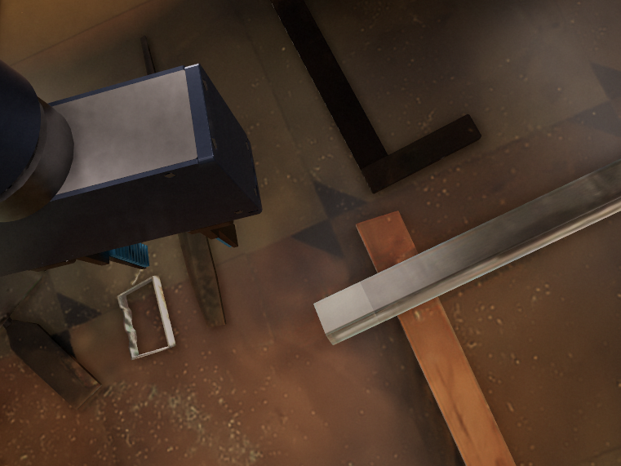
| measured depth of the black try square at pixel (x=343, y=117) | 49.1 cm |
| the spot at pixel (x=401, y=160) depth (from camera) | 47.8 cm |
| depth at the long silvery strip at pixel (x=376, y=292) | 43.6 cm |
| relative depth the spot at pixel (x=509, y=233) wrt the spot at pixel (x=204, y=175) | 24.6 cm |
| range to the dark steel file at pixel (x=188, y=245) | 49.8 cm |
| distance from camera to the spot at pixel (x=555, y=228) | 42.0 cm |
| sensor-to-spot at pixel (x=611, y=198) distance | 41.9 cm |
| the spot at pixel (x=77, y=210) observed depth | 19.2 cm |
